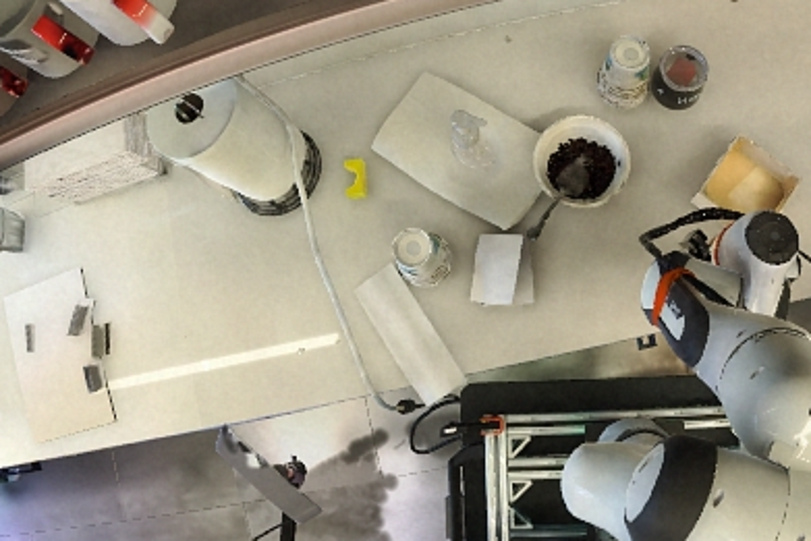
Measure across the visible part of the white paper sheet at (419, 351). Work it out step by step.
Actual size ~ 23.3 cm
Edges: (371, 276), (446, 393)
Size in pixels = sqrt((446 - 371)**2 + (393 - 276)**2) = 139 px
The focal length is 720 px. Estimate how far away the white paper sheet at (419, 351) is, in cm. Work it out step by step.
Distance = focal length * actual size / size in pixels = 720 * 23.3 / 139 = 120.7 cm
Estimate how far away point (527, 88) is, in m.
1.208
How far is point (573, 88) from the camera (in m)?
1.203
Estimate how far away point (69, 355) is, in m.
1.224
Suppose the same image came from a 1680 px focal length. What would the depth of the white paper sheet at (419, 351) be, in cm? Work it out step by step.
Distance = focal length * actual size / size in pixels = 1680 * 23.3 / 139 = 281.6 cm
